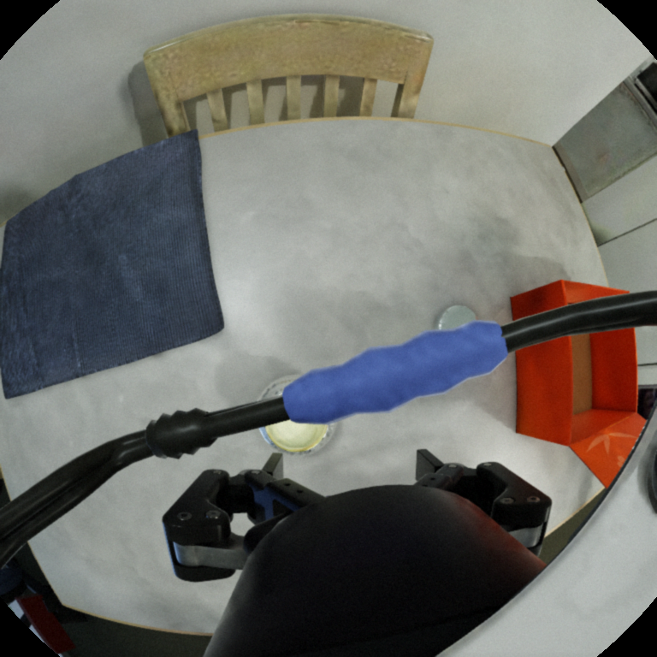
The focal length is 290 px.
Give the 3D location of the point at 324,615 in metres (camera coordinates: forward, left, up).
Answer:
(0.023, 0.000, -0.034)

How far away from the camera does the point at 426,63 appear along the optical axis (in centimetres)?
30.9

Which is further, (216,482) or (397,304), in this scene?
(397,304)

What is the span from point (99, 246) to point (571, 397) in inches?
24.27

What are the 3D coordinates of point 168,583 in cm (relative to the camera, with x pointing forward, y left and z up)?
(25.1, 22.3, -35.6)

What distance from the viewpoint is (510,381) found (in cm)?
34.3

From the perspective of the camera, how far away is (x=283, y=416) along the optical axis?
0.192ft

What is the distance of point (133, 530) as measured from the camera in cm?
26.0

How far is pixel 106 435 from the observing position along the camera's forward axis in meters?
0.275

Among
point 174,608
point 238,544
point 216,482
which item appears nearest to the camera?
point 238,544

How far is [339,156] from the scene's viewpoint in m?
0.358

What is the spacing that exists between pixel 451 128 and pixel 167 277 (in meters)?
0.505

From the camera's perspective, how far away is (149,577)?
24.9 cm

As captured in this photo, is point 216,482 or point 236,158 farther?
point 236,158

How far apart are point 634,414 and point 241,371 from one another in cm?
57.4

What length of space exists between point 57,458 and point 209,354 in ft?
0.978

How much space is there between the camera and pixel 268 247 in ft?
1.081

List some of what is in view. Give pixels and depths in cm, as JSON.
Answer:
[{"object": "wooden chair", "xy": [253, 50], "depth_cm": 27.0}, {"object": "dark blue cloth", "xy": [94, 255], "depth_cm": 29.9}]
